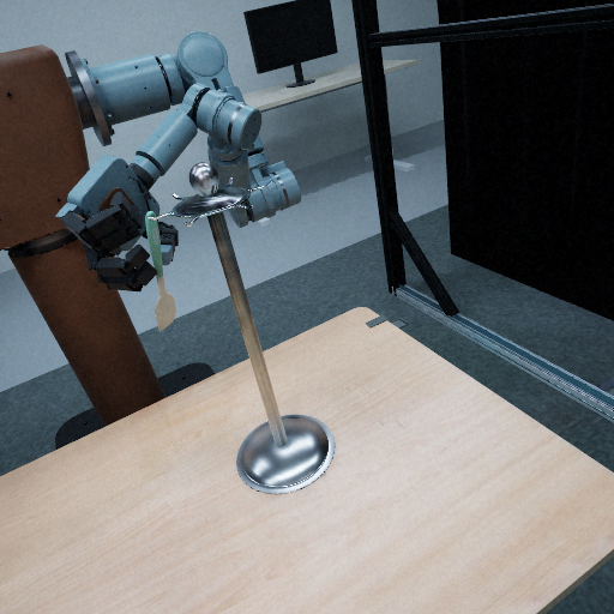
Q1. Which object lies further away from the lens, the spot at (72, 292) or the utensil stand located at (307, 440)?
A1. spot at (72, 292)

Q2. Distance of the teal handled spatula located at (164, 315) from the lens? (in cm)
A2. 72.9

Q3. For the log: distance between the utensil stand located at (307, 440) and the spot at (72, 292)? (in cm)
A3. 57.2

Q4. How much more remote from the camera is the spot at (22, 425) than the spot at (10, 480)? (in cm)
A4. 113.9

Q5. Where along the depth axis is the spot at (156, 102), counting from the camera? (in cm)
A5. 93.8

Q6. distance from camera to the spot at (66, 331)? (in cm)
A6. 100.4

